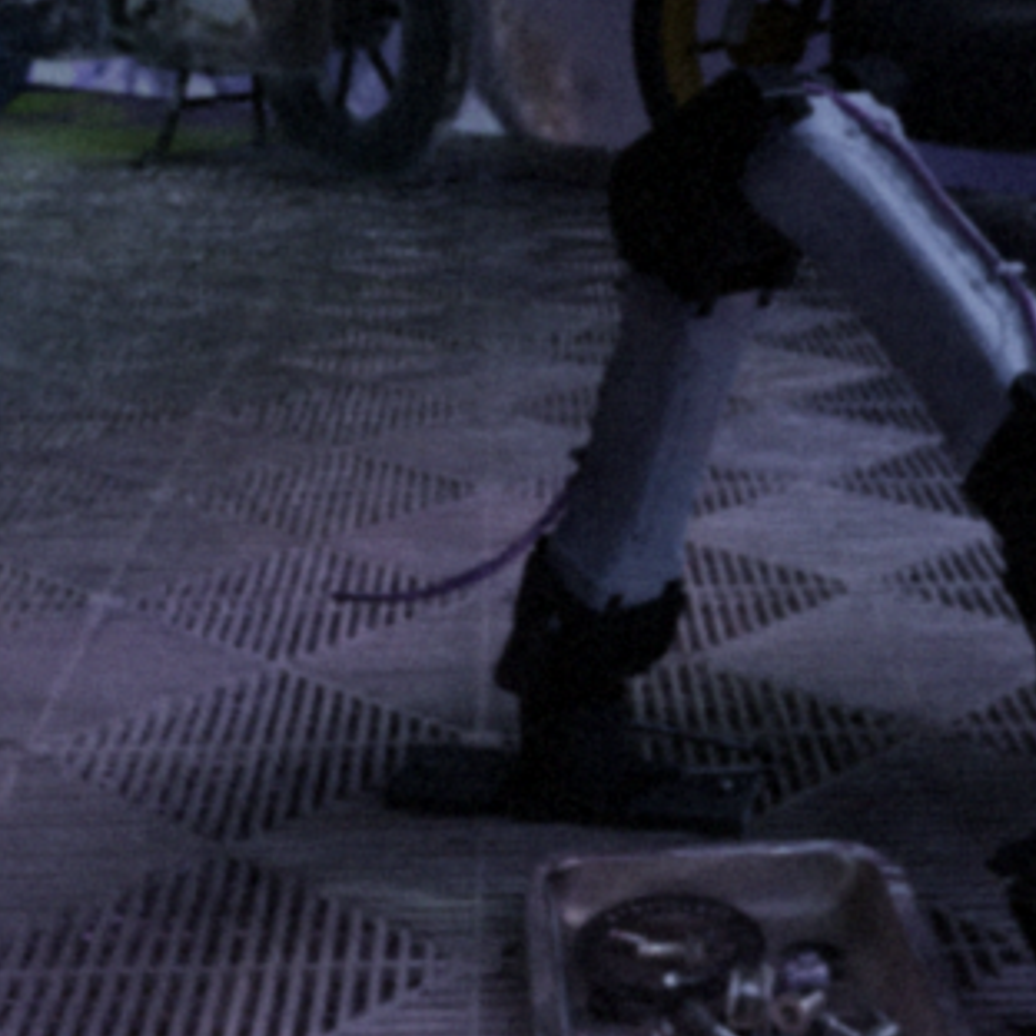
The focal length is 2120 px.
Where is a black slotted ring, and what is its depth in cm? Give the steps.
Position in the image: (596, 951)
Opposite edges: (571, 948), (767, 948)
Apparent span = 767 - 571 = 196 px
Real span ≈ 9.6 cm
Depth = focal length * real span / apparent span = 2120 * 9.6 / 196 = 103.8 cm
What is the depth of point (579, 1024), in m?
0.986
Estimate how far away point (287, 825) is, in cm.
120.3
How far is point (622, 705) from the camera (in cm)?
120.0
